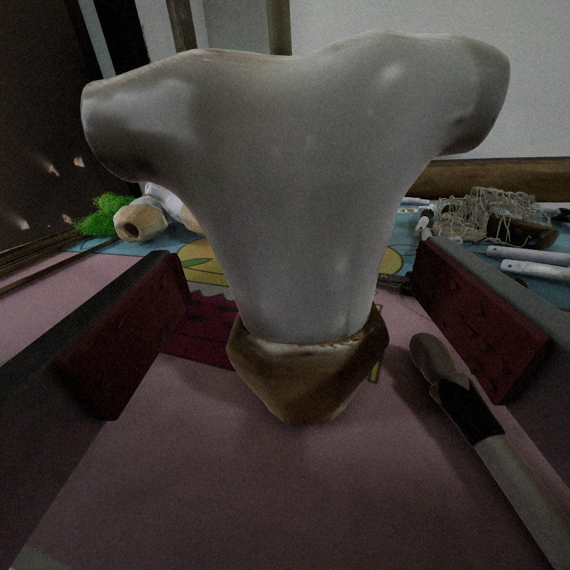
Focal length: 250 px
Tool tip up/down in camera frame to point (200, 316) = down
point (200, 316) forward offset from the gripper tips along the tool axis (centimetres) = 5.3
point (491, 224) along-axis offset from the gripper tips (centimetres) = 14.7
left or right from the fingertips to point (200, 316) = left
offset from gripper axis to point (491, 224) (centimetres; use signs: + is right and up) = [17.3, -3.3]
